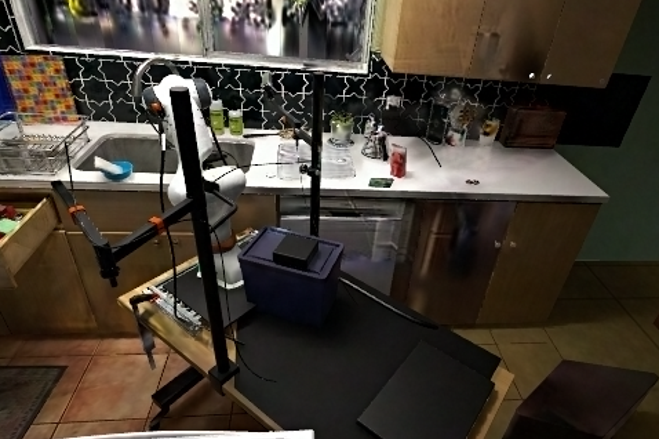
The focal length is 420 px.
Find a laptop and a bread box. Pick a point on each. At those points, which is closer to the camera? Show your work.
Laptop: pixel (447, 399), depth ≈ 120.9 cm
Bread box: pixel (532, 123), depth ≈ 239.0 cm
Comparison: 120.9 < 239.0
Closer to the camera: laptop
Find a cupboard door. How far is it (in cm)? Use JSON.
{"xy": [528, 265], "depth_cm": 225.0}
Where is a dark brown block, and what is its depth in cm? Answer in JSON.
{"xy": [542, 430], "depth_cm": 172.1}
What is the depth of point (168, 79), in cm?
146.6
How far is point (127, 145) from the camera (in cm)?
211.9
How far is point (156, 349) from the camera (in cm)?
213.9
